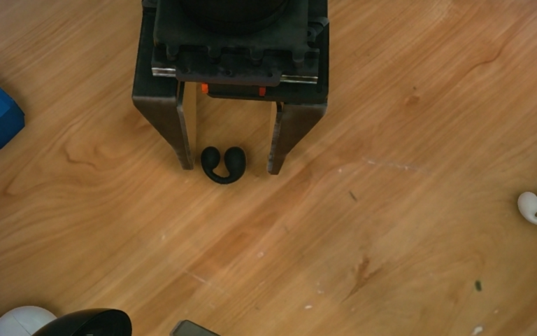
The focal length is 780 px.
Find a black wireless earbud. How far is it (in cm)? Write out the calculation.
Position in the image: (235, 166)
Edge pixels: (201, 165), (246, 165)
Span in pixels = 246 - 201 = 45 px
Physical span ≈ 2.7 cm
Depth = focal length · physical span / span in pixels = 780 · 2.7 / 45 = 46.8 cm
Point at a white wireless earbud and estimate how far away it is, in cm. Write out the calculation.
Position in the image: (528, 204)
Edge pixels: (527, 191), (527, 219)
Span in pixels = 219 - 191 = 28 px
Physical span ≈ 1.6 cm
Depth = focal length · physical span / span in pixels = 780 · 1.6 / 28 = 44.6 cm
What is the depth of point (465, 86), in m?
0.483
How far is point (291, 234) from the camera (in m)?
0.453
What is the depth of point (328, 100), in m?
0.477
